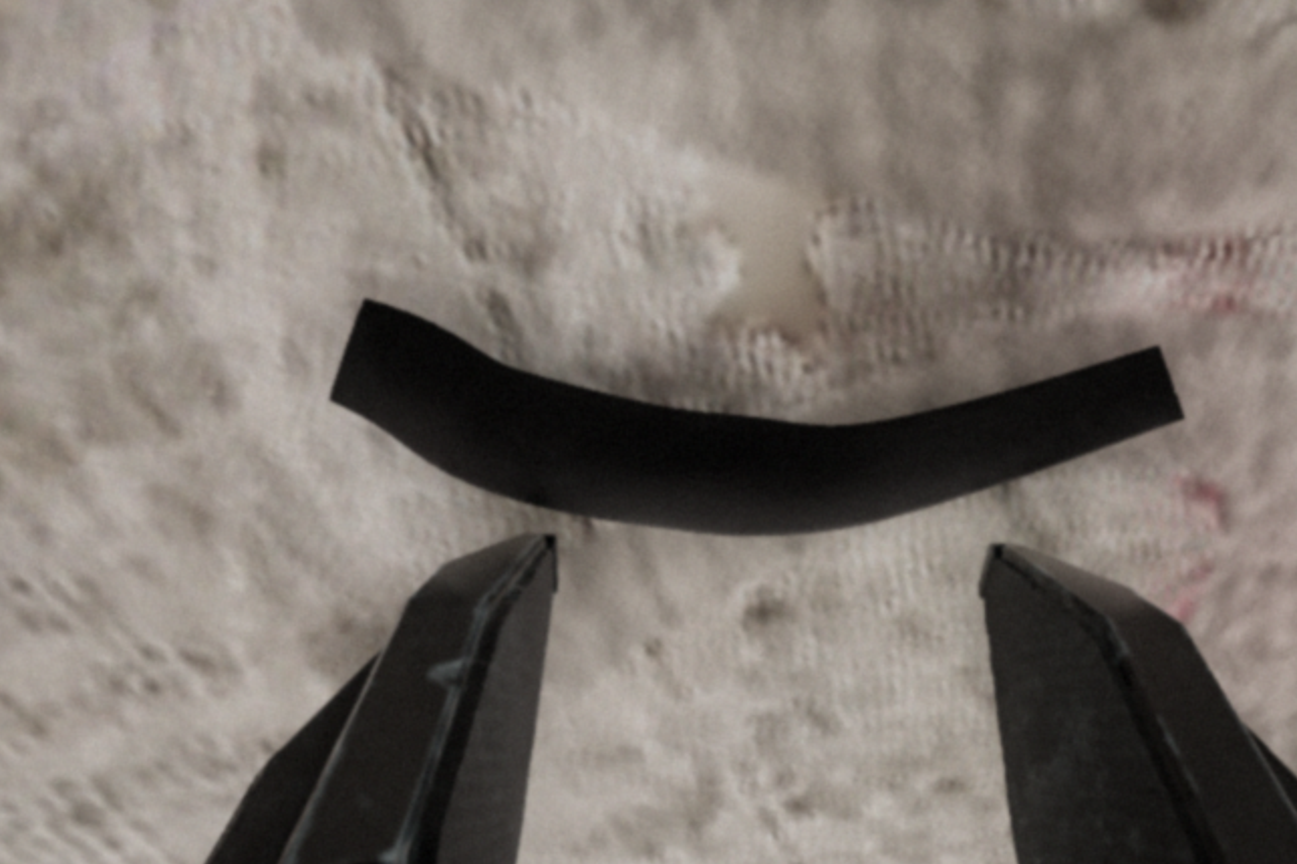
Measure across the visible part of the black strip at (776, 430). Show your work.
Physical size ~ 7.2 cm
Edge pixels: (340, 405), (1099, 449)
Apparent size = sqrt((1099 - 340)**2 + (449 - 405)**2) = 760 px
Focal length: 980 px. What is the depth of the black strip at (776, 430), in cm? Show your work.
Distance from the camera = focal length * physical size / apparent size = 980 * 7.2 / 760 = 9.3 cm
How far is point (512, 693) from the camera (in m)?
0.080
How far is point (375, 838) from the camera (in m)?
0.055
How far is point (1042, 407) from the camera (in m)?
0.093
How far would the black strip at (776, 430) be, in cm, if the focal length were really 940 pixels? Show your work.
Distance from the camera = focal length * physical size / apparent size = 940 * 7.2 / 760 = 8.9 cm
